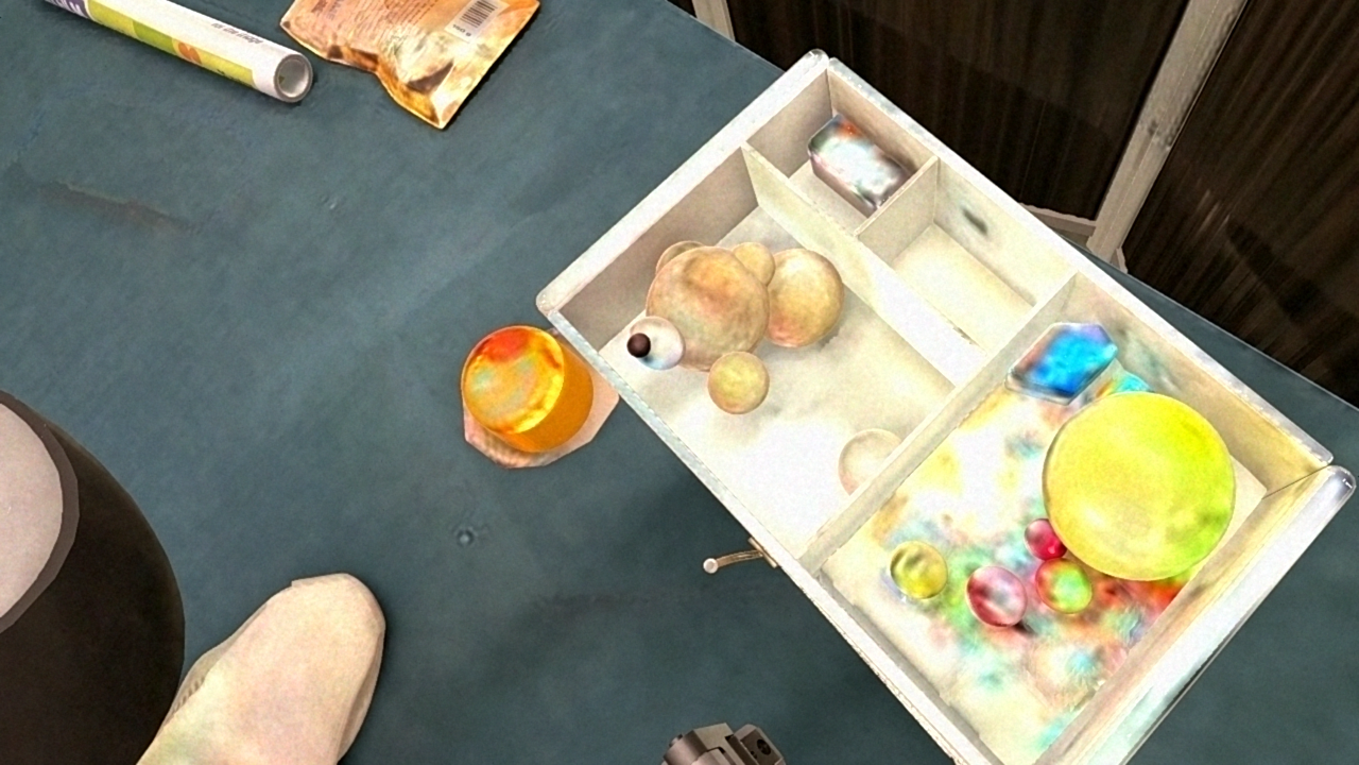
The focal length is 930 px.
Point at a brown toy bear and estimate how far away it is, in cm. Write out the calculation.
Pixel: (796, 302)
Endpoints: (656, 266), (797, 347)
Span in the image = √((797 − 656)² + (347 − 266)²) = 163 px
Physical span ≈ 5.5 cm
Depth = focal length × physical span / span in the image = 930 × 5.5 / 163 = 31.4 cm
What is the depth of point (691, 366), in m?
0.305
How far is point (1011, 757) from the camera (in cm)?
25.7
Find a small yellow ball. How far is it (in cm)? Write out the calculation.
Pixel: (929, 573)
Endpoints: (889, 570), (948, 570)
Span in the image = 948 − 889 = 59 px
Physical span ≈ 1.6 cm
Depth = focal length × physical span / span in the image = 930 × 1.6 / 59 = 25.2 cm
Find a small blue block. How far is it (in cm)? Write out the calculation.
Pixel: (1063, 372)
Endpoints: (1029, 396), (1100, 325)
Span in the image = √((1100 − 1029)² + (396 − 325)²) = 100 px
Physical span ≈ 2.9 cm
Depth = focal length × physical span / span in the image = 930 × 2.9 / 100 = 27.0 cm
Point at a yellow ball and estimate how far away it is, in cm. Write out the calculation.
Pixel: (1157, 456)
Endpoints: (1138, 392), (1138, 579)
Span in the image = 579 − 392 = 187 px
Physical span ≈ 4.7 cm
Depth = focal length × physical span / span in the image = 930 × 4.7 / 187 = 23.4 cm
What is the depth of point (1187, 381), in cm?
26.6
